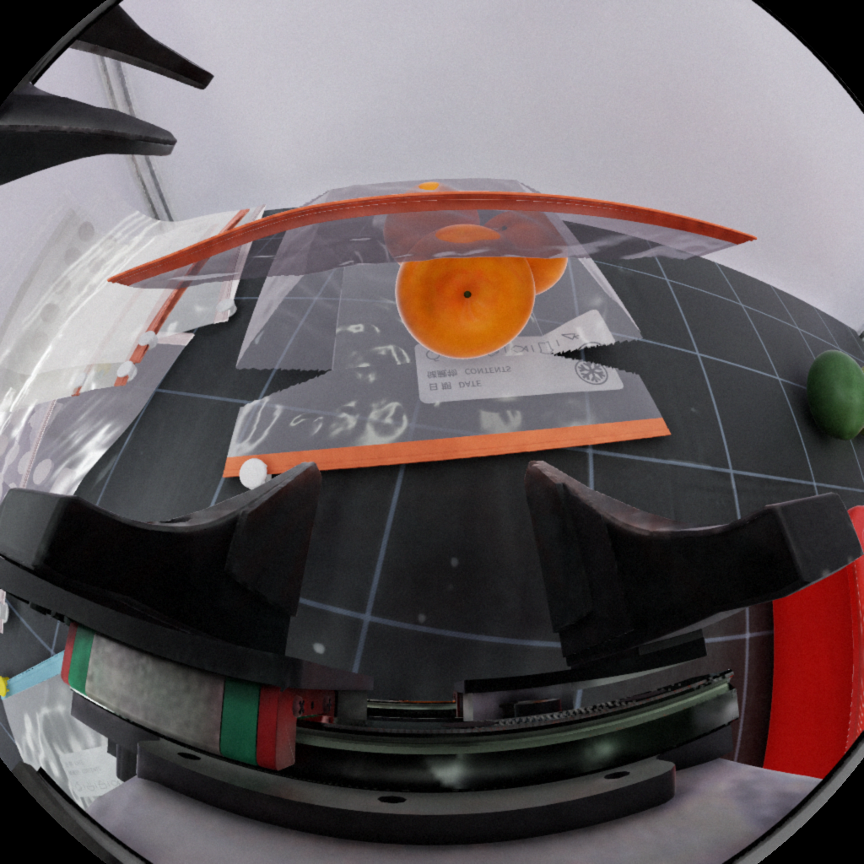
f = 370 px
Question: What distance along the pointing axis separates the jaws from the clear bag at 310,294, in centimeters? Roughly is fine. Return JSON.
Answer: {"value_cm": 16}

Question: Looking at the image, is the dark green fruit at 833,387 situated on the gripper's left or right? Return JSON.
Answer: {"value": "right"}

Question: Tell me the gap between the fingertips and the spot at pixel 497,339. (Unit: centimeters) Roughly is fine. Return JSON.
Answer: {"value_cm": 11}

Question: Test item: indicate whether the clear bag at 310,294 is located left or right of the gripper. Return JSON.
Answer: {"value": "left"}

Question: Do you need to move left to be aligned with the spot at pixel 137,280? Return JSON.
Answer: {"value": true}

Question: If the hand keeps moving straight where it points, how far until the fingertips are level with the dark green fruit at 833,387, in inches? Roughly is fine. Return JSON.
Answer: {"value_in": 2}

